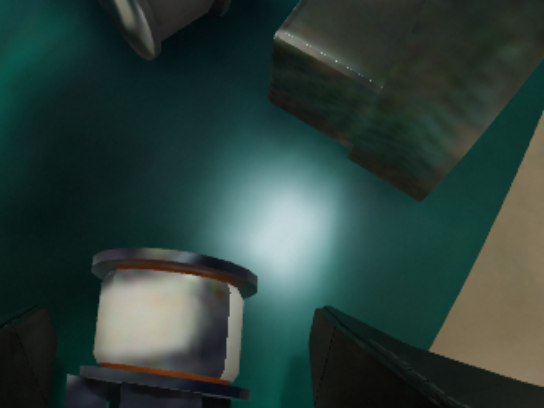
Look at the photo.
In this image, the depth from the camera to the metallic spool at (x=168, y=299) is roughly 104 millimetres.
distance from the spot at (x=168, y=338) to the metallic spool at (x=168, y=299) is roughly 7 millimetres
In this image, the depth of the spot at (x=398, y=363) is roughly 69 millimetres.
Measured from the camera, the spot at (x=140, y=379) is 97 millimetres away.
